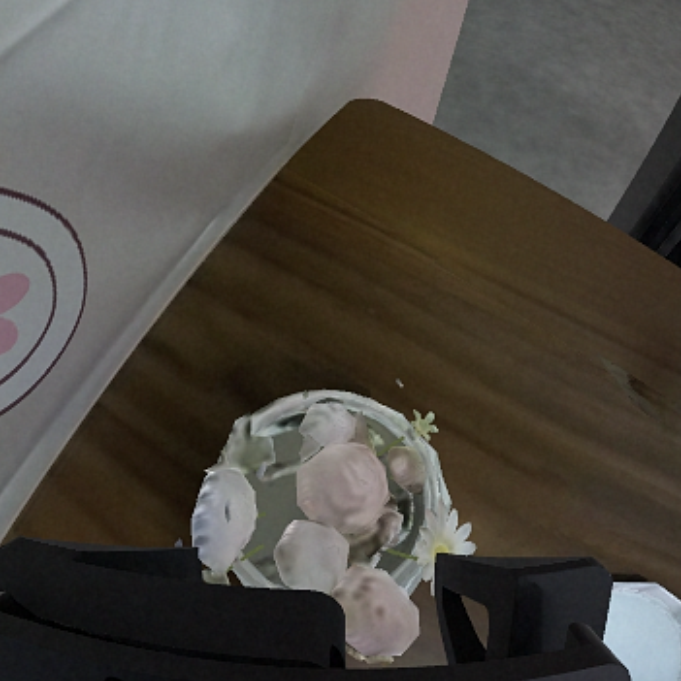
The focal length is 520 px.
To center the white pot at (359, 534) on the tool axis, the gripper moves 0.014 m to the right and 0.008 m up.
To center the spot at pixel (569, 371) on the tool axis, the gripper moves 0.145 m to the right and 0.052 m up.
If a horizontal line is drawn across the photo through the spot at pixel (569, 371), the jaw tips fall below it.
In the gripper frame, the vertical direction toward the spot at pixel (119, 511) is down.
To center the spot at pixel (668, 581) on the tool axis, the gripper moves 0.197 m to the right and 0.076 m down.
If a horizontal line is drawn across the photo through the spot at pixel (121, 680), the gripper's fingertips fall above it.
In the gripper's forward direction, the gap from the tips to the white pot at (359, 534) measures 0.016 m.
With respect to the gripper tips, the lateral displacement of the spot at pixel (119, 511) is 0.124 m to the left.
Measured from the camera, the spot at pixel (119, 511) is 0.257 m away.
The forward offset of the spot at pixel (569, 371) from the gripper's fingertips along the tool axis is 0.148 m.
